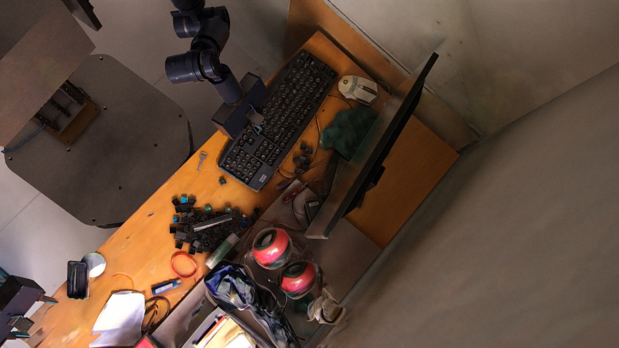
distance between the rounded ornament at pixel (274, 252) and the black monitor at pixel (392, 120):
42.7cm
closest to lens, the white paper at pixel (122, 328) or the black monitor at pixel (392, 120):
The black monitor
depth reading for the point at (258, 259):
119.6cm
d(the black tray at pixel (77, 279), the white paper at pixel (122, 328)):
17.7cm
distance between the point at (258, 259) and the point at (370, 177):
35.0cm
